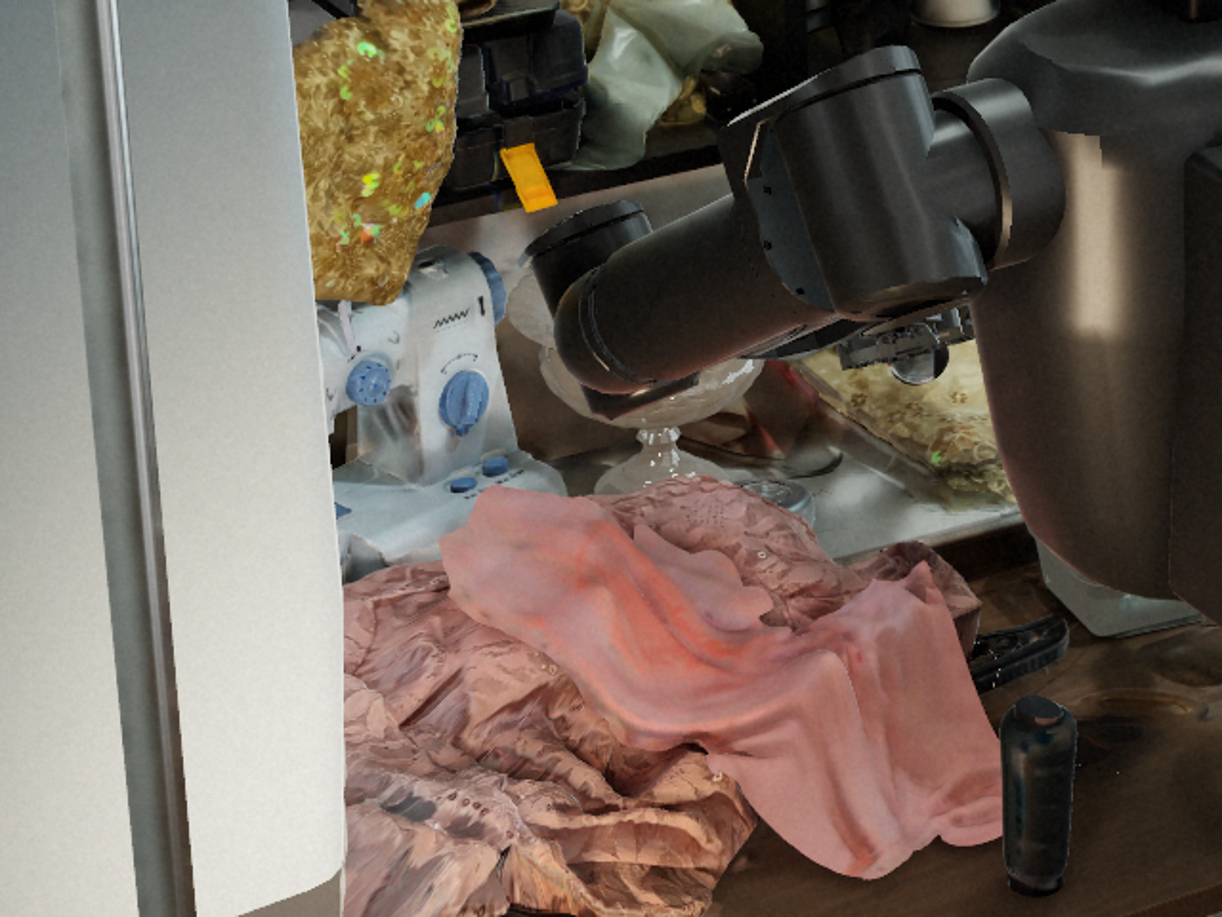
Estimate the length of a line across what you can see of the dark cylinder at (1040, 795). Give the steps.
Real size: about 4.4 cm
Opposite edges: (1002, 795), (1072, 795)
Apparent size = 1072 - 1002 = 70 px
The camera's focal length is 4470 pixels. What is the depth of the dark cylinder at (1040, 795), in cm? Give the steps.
Depth = focal length * real size / apparent size = 4470 * 4.4 / 70 = 281.0 cm
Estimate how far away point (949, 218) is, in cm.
242.9
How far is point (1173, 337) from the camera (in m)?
2.479
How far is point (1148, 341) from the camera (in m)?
2.480
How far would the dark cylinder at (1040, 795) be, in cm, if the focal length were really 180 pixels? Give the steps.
Depth = focal length * real size / apparent size = 180 * 4.4 / 70 = 11.3 cm
